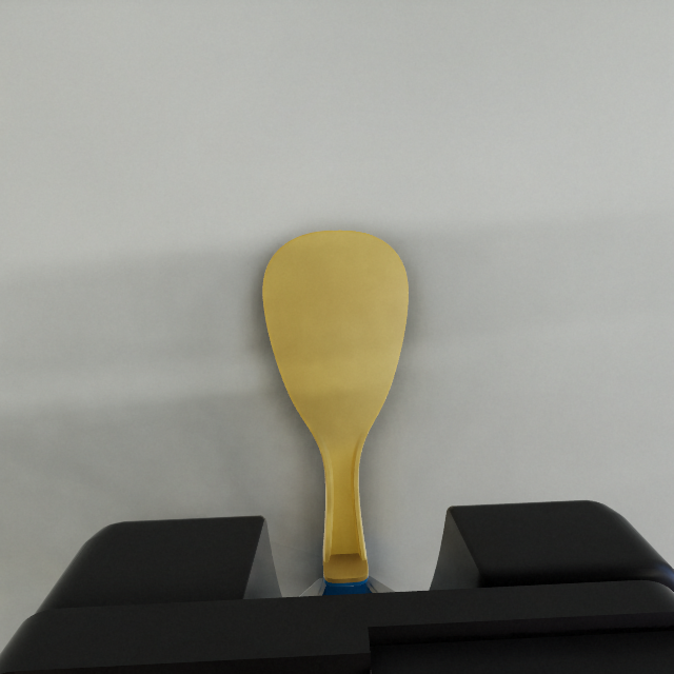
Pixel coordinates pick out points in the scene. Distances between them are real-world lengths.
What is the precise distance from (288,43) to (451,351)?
9.7 cm

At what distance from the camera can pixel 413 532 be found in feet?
0.46

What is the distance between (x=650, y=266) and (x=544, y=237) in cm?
3.5

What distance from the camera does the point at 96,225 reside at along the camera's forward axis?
11.5cm

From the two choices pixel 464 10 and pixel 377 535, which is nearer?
pixel 464 10

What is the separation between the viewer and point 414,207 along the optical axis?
0.12 m

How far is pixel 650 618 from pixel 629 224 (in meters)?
0.12

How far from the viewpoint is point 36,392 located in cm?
12.5

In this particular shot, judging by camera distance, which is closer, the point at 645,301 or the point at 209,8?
the point at 209,8

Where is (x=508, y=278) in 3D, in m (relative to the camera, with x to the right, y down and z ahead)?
(0.052, -0.018, 0.124)

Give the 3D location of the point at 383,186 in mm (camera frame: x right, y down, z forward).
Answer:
(13, -43, 117)

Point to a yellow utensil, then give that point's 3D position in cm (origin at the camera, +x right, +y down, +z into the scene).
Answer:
(340,277), at (0.1, -1.6, 11.2)

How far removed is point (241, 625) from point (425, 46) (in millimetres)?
131

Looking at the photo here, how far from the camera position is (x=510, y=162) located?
0.12 meters

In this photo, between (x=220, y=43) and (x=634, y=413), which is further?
(x=634, y=413)

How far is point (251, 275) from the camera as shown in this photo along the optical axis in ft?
0.39

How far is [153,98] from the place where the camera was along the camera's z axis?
4.30 inches

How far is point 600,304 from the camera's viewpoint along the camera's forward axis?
0.416 ft
